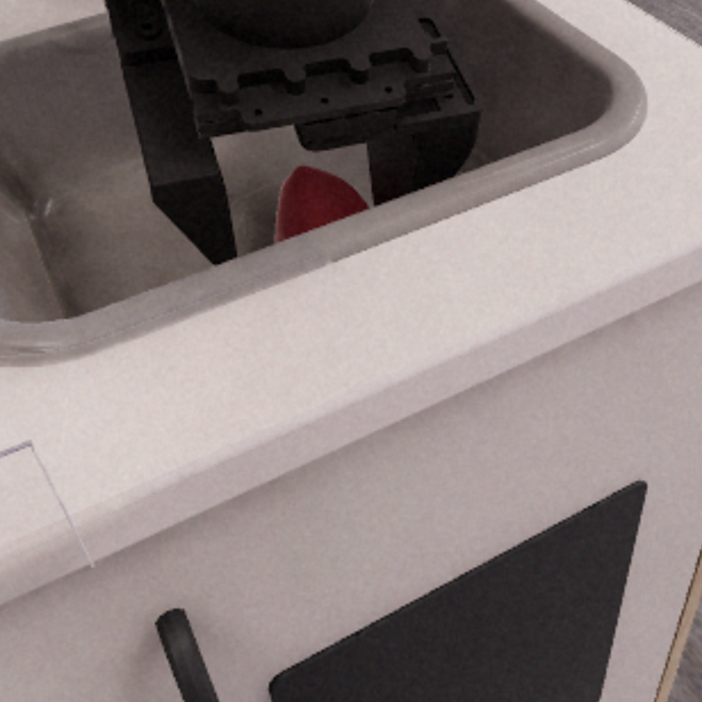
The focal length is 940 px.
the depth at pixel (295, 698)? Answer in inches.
~13.5 inches

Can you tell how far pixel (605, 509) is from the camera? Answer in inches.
~14.4 inches

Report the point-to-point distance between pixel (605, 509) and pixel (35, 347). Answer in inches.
~8.7 inches

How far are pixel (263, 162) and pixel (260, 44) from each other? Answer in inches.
~5.6 inches

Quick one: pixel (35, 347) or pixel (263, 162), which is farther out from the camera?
Pixel (263, 162)

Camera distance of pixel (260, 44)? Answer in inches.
~10.7 inches

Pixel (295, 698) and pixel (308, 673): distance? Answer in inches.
~0.5 inches

